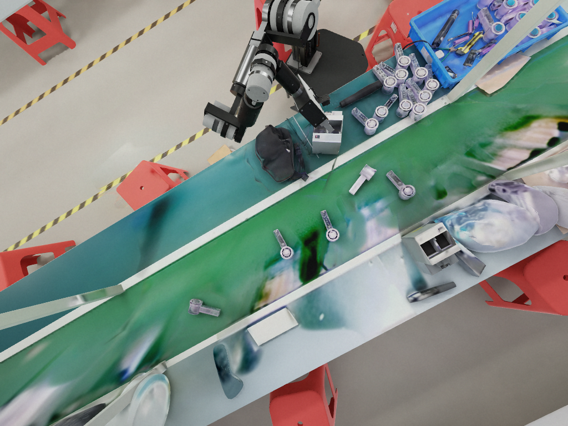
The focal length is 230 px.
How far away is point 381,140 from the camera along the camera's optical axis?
43.73 inches

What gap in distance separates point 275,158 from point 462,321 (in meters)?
1.72

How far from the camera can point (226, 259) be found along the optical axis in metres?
1.16

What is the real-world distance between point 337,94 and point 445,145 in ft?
1.84

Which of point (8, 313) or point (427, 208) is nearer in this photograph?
point (8, 313)

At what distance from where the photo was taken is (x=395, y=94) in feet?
3.59

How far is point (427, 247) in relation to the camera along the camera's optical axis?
0.95m

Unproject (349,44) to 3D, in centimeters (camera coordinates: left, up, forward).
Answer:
(-44.6, 114.5, 158.7)

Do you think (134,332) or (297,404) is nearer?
(134,332)

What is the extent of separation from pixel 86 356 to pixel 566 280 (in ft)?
8.02

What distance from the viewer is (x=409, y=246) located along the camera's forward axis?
3.336ft

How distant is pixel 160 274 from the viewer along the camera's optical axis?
3.903 feet

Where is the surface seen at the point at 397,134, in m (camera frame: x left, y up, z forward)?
(-0.542, 0.373, 1.114)

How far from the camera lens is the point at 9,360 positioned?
1244mm

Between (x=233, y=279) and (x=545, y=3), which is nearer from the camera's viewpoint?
(x=545, y=3)

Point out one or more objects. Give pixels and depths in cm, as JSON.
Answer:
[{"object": "screw feeder", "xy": [435, 253], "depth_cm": 92.8}, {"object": "black bag", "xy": [271, 159], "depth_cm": 110.7}, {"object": "handheld fan", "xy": [366, 173], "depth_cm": 106.4}]

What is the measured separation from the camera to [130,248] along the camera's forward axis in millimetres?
1215

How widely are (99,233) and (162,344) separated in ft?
2.20
